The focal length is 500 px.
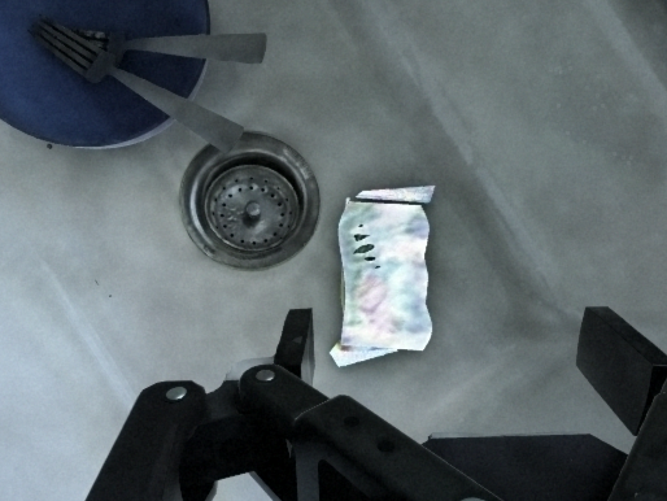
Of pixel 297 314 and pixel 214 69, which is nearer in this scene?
pixel 297 314

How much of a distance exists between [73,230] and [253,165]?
0.506ft

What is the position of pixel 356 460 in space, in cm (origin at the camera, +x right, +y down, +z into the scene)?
(0.4, 3.4, 7.8)

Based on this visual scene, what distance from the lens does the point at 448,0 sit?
341mm

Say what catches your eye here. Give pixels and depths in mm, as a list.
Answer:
- small fork [194,47]: 356 mm
- large fork [192,118]: 343 mm
- sink drain stopper [249,190]: 460 mm

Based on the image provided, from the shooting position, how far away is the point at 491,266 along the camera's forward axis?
40.6 centimetres

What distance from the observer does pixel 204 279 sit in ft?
1.346

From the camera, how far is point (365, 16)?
16.51 inches

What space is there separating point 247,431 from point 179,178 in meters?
0.349

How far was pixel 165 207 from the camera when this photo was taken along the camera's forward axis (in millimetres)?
417

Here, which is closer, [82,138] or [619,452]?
[619,452]

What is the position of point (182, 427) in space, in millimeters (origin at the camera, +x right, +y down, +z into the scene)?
(-29, 35, 96)

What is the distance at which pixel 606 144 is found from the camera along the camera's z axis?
28.1cm

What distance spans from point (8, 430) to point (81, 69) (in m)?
0.266

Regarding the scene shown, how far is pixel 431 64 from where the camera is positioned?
39.6 centimetres

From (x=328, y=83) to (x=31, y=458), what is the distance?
338 mm

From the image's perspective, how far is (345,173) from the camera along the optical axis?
1.376ft

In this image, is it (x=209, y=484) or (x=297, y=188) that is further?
(x=297, y=188)
